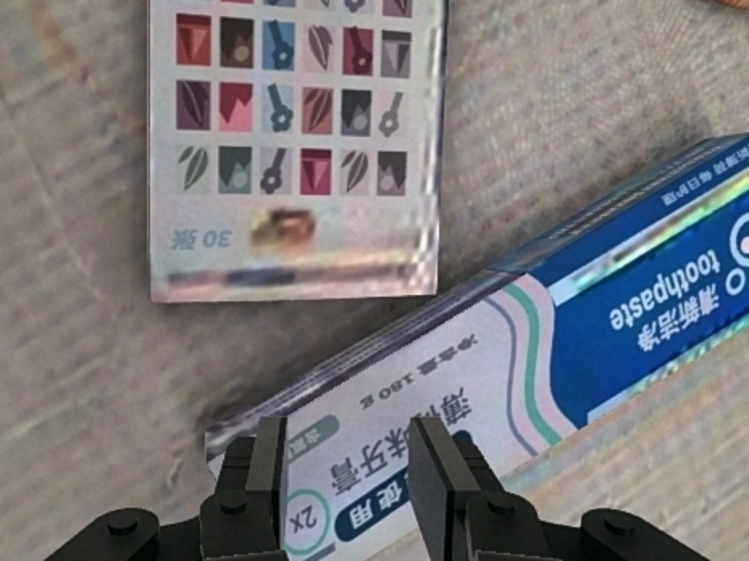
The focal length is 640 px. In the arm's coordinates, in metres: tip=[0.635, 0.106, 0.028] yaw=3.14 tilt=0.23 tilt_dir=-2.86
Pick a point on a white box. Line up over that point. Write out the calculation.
White box: pixel (242, 105)
Where the gripper would land: (283, 368)
Offset right in the picture ≈ -0.016 m
Offset up in the picture ≈ 0.091 m
Picture right, in the arm's axes = (cos(yaw), sin(yaw)) = (cos(3.14), sin(3.14)) = (-1.000, 0.002)
Picture up, in the arm's axes = (-sin(yaw), cos(yaw)) = (-0.002, -1.000)
Move = offset right × picture right + offset up × picture up = -0.016 × (-1.000, 0.002) + 0.091 × (-0.002, -1.000) = (0.016, -0.091) m
Target = tip + move = (0.635, 0.106) + (0.016, -0.091) = (0.651, 0.015) m
Length of the move = √(0.016² + (-0.091)²) = 0.092 m
Already lined up (within 0.02 m)? 0.092 ≥ 0.02, so no
